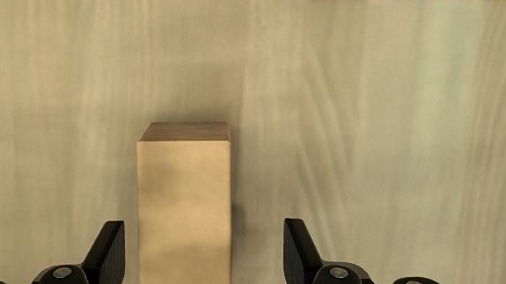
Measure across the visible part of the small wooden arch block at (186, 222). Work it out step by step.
Real size ≈ 3.6 cm
Edges: (138, 224), (231, 222)
Apparent size = √((231 - 138)² + (224 - 222)²) = 93 px
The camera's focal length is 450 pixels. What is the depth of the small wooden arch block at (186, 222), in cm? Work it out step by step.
Depth = focal length · real size / apparent size = 450 · 3.6 / 93 = 17.4 cm
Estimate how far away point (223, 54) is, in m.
0.205
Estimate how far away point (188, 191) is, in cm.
17.2
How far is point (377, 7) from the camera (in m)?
0.202
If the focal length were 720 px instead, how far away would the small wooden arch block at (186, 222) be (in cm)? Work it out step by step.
Depth = focal length · real size / apparent size = 720 · 3.6 / 93 = 27.9 cm
